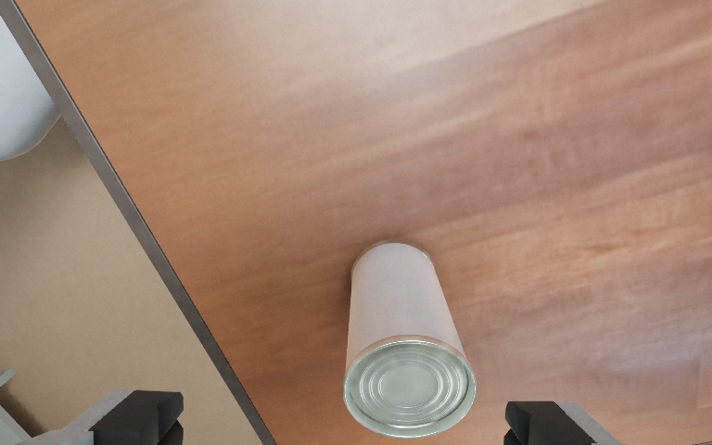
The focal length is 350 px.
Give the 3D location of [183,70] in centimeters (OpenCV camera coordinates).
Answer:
(-8.9, -7.8, 17.8)

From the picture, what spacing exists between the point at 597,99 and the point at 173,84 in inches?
8.61

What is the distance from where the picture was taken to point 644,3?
6.38 inches

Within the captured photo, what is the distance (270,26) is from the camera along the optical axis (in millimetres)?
170

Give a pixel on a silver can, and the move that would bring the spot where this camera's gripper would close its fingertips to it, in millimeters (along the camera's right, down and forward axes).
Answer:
(387, 364), offset (15, 8, 53)

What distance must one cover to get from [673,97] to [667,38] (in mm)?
29

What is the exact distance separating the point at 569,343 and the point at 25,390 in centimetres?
182.8

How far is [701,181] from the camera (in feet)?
0.633

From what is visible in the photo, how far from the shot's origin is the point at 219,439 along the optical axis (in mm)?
1376

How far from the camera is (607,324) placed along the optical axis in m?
0.231

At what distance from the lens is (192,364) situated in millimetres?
1231

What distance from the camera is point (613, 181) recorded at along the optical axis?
0.194m

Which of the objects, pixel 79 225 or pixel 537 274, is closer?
pixel 537 274

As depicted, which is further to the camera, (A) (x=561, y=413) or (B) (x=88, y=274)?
(B) (x=88, y=274)

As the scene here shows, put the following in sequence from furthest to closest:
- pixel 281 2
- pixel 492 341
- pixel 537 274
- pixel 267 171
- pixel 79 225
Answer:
pixel 79 225 > pixel 492 341 > pixel 537 274 > pixel 267 171 > pixel 281 2

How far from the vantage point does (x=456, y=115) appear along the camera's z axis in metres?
0.183

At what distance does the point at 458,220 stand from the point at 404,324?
90 millimetres

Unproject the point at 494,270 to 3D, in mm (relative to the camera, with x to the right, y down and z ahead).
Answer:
(87, 30, 218)
